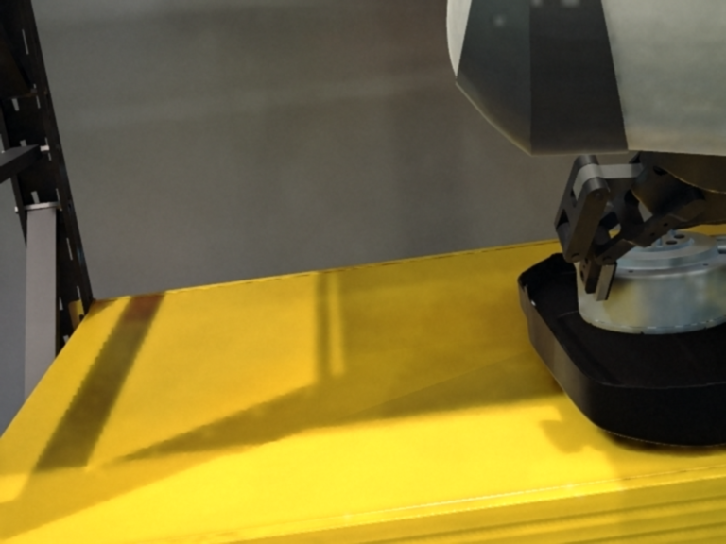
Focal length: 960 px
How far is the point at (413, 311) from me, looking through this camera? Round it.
That's 84 cm.
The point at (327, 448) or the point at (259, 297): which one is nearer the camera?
That's the point at (327, 448).
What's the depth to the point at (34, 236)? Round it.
The depth is 92 cm.
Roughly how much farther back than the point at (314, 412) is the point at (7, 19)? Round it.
Around 24 cm deeper.
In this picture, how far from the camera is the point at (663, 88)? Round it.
28 cm or so.
